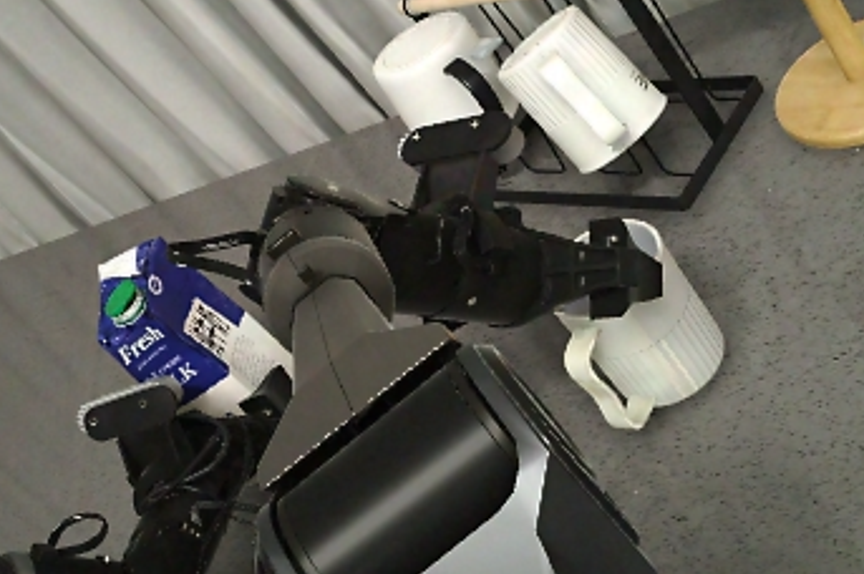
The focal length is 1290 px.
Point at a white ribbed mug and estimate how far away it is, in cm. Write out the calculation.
Pixel: (562, 74)
Endpoints: (529, 37), (631, 143)
Size in the image = √((631 - 529)² + (143 - 37)²) = 147 px
Physical size ≈ 10.9 cm
Distance = focal length · physical size / size in the image = 1290 · 10.9 / 147 = 95.7 cm
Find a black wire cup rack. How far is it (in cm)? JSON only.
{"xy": [711, 124], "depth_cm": 95.8}
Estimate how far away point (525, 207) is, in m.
1.081
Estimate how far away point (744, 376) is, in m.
0.803
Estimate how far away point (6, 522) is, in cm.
124.1
